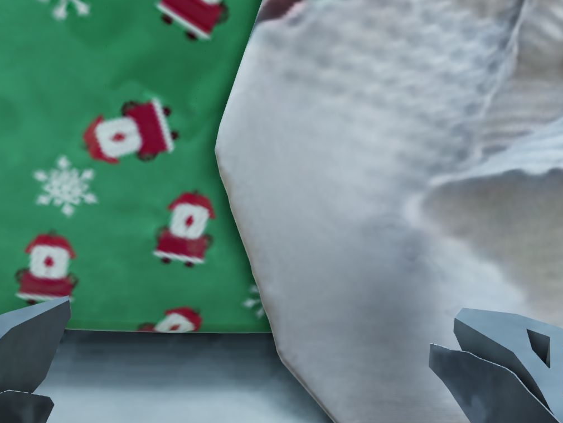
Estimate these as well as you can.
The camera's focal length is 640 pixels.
Input: depth from camera for point [513, 307]
[centimeters]
Output: 19.5 cm.
Input: Of the two, point [356, 95] and point [145, 411], which is closest to the camera?
Output: Point [356, 95].
Input: what is distance of point [486, 237] to the camera
[centimeters]
Output: 18.2 cm.
Input: camera to point [562, 90] distance pls
[centimeters]
Output: 16.6 cm.
Input: how far away is point [320, 259] from the camera in this shot
[centimeters]
Output: 17.4 cm.
Input: What distance is point [158, 407] from the camera at in centimeters?
Output: 19.7 cm.
